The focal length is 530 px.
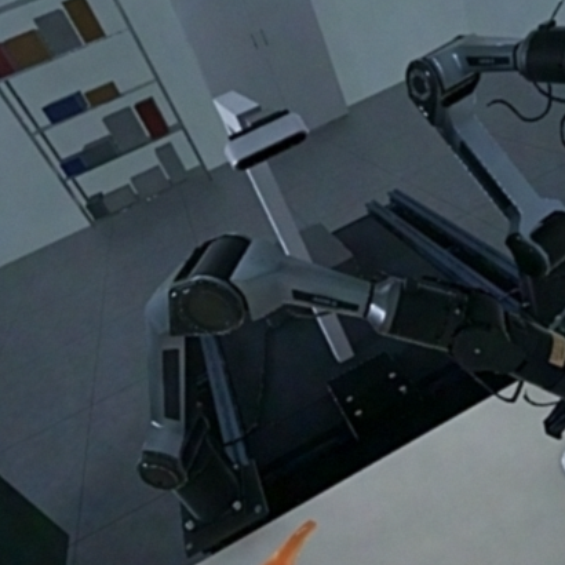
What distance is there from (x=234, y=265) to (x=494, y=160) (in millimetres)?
436

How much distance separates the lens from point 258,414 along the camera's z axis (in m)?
0.953

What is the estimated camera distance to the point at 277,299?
0.508 metres

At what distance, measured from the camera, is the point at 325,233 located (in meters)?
1.310

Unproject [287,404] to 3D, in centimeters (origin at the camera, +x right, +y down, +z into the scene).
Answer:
(1.1, 22.1, 94.7)

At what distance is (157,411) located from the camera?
0.644 meters

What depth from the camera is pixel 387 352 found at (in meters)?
0.949

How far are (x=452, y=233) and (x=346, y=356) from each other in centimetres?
40.1

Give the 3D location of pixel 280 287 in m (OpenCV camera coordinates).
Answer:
(0.000, 0.006, 0.500)

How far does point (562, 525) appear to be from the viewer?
547mm

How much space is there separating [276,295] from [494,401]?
0.432m

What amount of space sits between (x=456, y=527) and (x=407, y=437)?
0.647 feet

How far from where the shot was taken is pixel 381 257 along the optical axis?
125.0 cm

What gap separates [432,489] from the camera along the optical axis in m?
0.666

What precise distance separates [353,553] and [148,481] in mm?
274

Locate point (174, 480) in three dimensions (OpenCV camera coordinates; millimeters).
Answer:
(-131, 248, 669)

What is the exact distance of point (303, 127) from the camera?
1.921 feet
